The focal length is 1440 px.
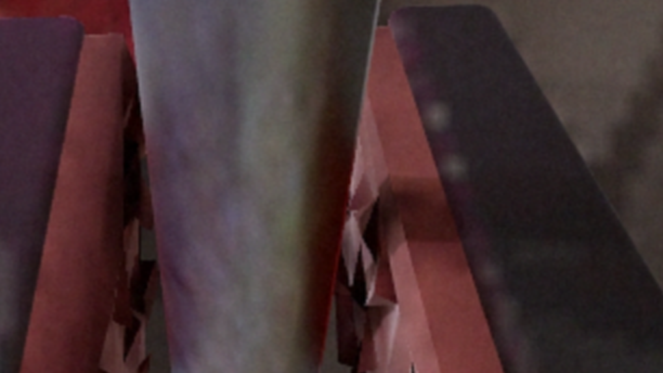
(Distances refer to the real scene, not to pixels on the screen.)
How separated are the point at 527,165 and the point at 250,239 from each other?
0.011 m

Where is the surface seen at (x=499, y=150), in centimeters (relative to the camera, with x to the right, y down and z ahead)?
(0.7, -0.1, 5.8)

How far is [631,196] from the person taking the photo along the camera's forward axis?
0.613 ft

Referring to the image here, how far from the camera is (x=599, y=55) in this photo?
6.74 inches

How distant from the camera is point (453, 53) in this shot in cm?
6.7

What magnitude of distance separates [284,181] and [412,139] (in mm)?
11

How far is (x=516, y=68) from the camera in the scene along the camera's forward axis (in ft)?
0.215

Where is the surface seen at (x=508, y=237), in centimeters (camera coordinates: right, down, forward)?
(0.6, 0.2, 5.2)

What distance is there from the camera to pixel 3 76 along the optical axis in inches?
2.53

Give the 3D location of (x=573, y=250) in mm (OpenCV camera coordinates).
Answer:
(8, 2, 51)

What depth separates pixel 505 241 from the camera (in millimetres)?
51

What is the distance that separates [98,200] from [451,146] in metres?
0.014

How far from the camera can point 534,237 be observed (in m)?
0.052

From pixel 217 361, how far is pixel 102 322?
16mm

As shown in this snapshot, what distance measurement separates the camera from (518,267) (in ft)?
0.164

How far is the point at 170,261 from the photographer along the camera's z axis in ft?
0.195
